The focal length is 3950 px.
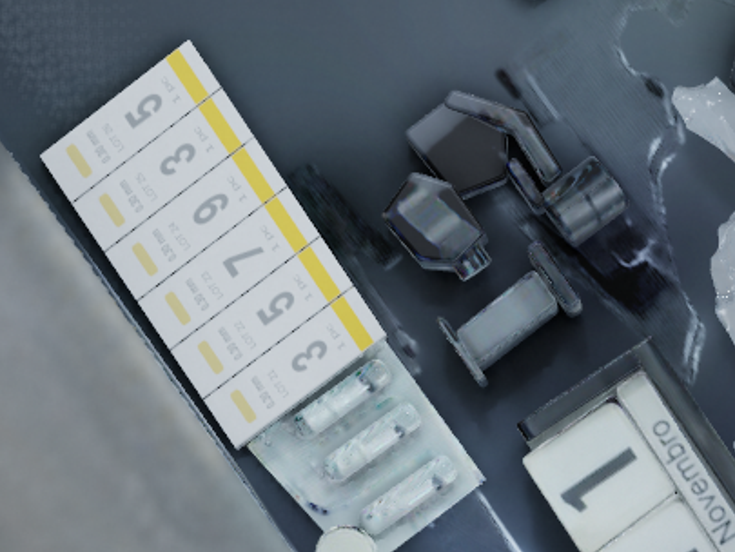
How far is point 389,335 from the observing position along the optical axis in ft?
6.505

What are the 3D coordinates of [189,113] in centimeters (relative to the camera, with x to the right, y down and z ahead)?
(-9.0, -8.2, 199.0)

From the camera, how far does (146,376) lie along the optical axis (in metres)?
1.719

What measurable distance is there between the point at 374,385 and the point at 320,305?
0.160ft

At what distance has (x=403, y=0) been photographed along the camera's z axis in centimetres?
200.1

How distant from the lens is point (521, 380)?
6.480 feet

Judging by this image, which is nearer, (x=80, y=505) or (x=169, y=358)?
(x=80, y=505)

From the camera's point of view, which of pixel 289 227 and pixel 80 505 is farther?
pixel 289 227

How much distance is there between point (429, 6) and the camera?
200.0cm

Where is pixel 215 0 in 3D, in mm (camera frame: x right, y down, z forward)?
(-77, -140, 2008)

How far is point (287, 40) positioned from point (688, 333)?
252mm

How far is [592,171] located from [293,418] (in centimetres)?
19.5

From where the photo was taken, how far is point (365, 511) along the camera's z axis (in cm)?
196.1

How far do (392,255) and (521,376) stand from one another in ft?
0.293

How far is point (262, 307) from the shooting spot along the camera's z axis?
77.82 inches

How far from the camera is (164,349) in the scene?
1.991 metres

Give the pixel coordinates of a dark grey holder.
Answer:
(474, 140)
